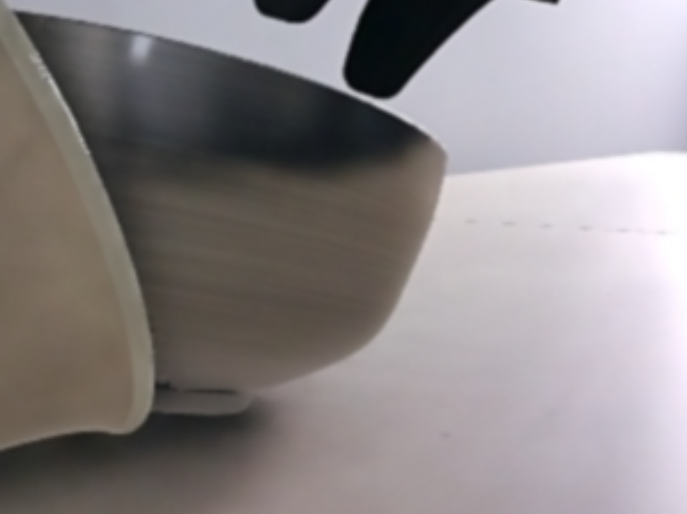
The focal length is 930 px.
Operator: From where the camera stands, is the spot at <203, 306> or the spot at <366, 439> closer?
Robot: spot at <203, 306>
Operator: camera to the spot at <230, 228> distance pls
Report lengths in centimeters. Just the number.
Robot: 16.4
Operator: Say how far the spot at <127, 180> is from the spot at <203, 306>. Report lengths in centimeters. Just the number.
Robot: 2.6
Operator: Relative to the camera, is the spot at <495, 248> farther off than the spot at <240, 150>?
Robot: yep
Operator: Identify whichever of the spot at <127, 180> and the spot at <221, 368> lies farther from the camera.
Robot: spot at <221, 368>
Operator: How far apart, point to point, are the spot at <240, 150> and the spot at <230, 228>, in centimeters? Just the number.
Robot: 1.4
